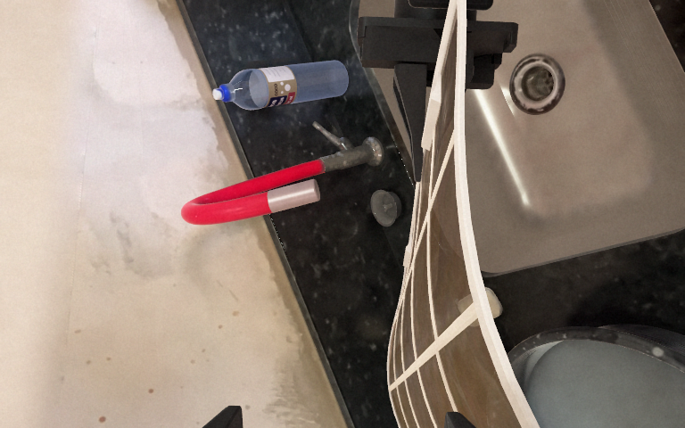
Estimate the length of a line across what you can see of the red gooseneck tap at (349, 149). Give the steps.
True size ~ 4.3 cm
Edge pixels: (348, 140), (352, 166)
Size in the image = sqrt((352 - 348)**2 + (166 - 140)**2) = 26 px
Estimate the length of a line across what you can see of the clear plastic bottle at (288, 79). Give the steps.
True size ~ 5.7 cm
Edge pixels: (286, 65), (292, 103)
Size in the image = sqrt((292 - 286)**2 + (103 - 65)**2) = 38 px
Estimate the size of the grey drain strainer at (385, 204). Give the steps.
True size ~ 6.0 cm
Edge pixels: (385, 190), (385, 226)
Size in the image = 226 - 190 = 36 px
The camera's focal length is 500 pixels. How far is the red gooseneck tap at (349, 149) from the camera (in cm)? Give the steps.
Distance from the camera = focal length * true size / size in the image = 500 * 4.3 / 26 = 82.7 cm
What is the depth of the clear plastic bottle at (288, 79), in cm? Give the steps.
Distance from the camera = focal length * true size / size in the image = 500 * 5.7 / 38 = 75.0 cm
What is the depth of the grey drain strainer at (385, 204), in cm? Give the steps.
Distance from the camera = focal length * true size / size in the image = 500 * 6.0 / 36 = 83.3 cm
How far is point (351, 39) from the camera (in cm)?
79.2
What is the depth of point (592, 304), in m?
0.595
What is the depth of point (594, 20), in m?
0.697
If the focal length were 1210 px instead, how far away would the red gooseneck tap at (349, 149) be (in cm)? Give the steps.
Distance from the camera = focal length * true size / size in the image = 1210 * 4.3 / 26 = 200.1 cm
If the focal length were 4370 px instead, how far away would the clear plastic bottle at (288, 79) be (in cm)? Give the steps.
Distance from the camera = focal length * true size / size in the image = 4370 * 5.7 / 38 = 655.5 cm
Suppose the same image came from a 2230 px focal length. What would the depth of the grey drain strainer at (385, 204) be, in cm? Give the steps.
Distance from the camera = focal length * true size / size in the image = 2230 * 6.0 / 36 = 371.7 cm
